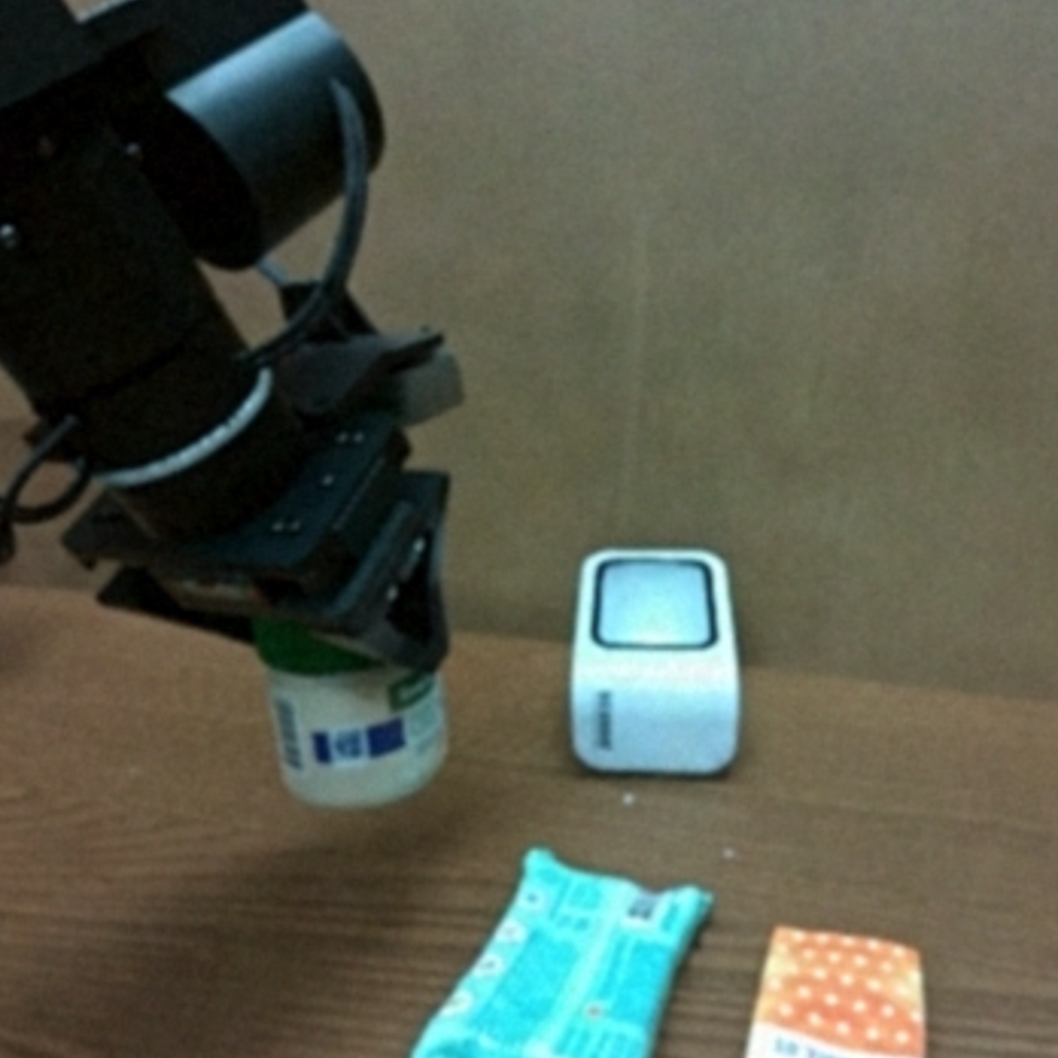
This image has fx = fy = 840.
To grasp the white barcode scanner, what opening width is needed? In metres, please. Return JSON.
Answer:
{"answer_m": 0.085}
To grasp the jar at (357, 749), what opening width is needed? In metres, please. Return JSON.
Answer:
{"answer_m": 0.063}
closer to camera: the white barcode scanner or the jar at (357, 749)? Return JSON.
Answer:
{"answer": "jar"}
